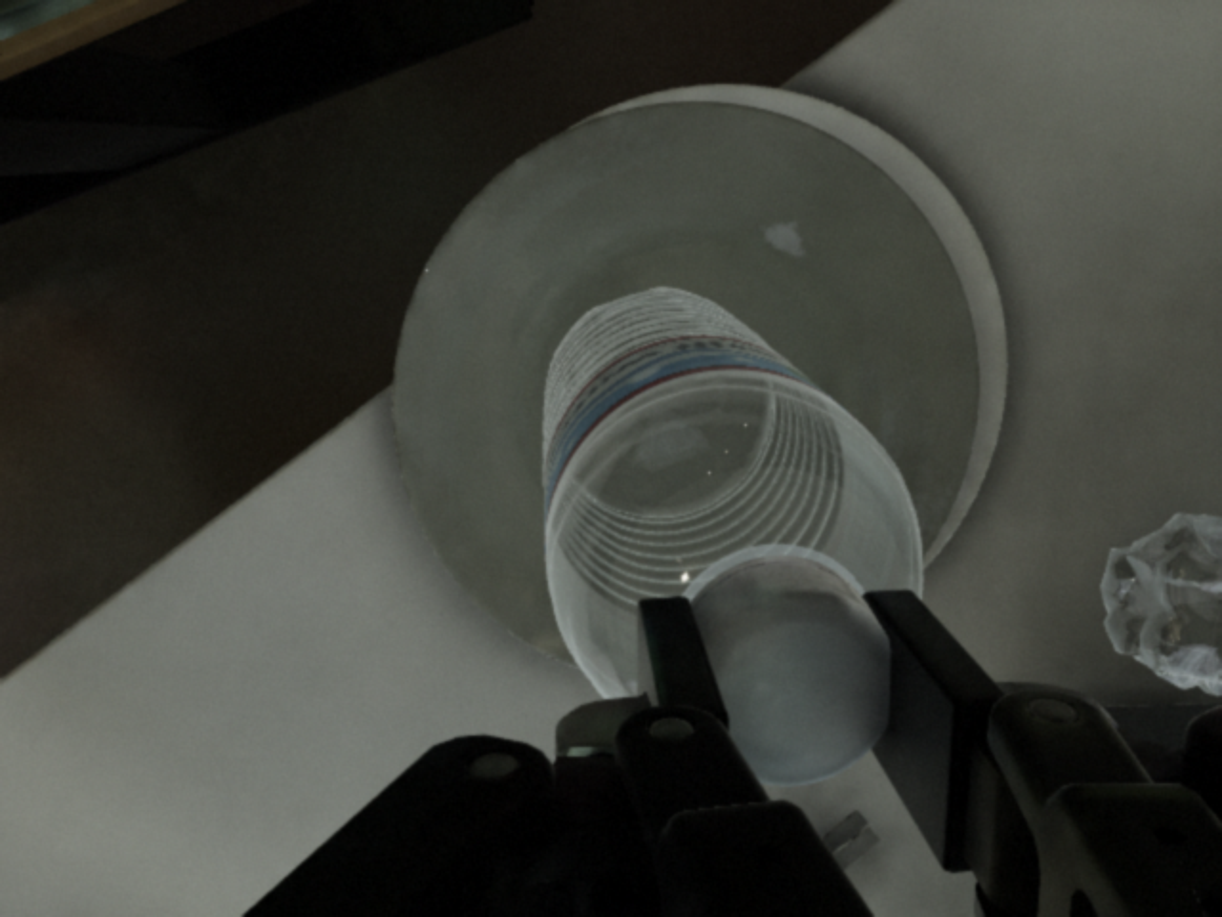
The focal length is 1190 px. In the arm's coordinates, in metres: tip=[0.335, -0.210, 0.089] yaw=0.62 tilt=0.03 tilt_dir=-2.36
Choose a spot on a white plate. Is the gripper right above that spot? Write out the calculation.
White plate: at (890, 149)
Going straight down, the gripper lands at: (755, 627)
Error right in the image ~ 0.066 m
Error up in the image ~ 0.070 m
Image right, in the arm's axes = (cos(yaw), sin(yaw)) = (cos(0.62), sin(0.62)) = (0.814, 0.581)
Image up, in the arm's axes = (-sin(yaw), cos(yaw)) = (-0.581, 0.814)
Move = error right * image right + error up * image up = 0.066 * (0.814, 0.581) + 0.070 * (-0.581, 0.814) = (0.013, 0.095) m
Goal = tip + move = (0.335, -0.210) + (0.013, 0.095) = (0.348, -0.115) m
Length of the move = sqrt(0.013**2 + 0.095**2) = 0.096 m
Lined up (within 0.02 m)? 0.096 >= 0.02, so no
